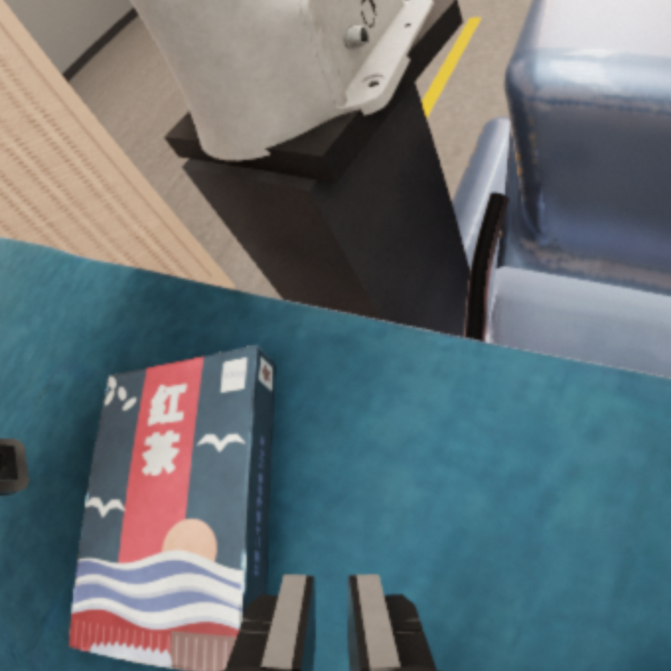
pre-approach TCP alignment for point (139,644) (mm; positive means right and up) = -81, -71
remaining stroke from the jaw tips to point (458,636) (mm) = 60
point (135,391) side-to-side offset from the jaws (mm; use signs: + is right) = -102
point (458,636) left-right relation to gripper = right
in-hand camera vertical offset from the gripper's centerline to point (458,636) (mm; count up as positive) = -49
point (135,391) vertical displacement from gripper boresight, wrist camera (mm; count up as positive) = 26
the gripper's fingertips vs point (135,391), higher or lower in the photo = lower
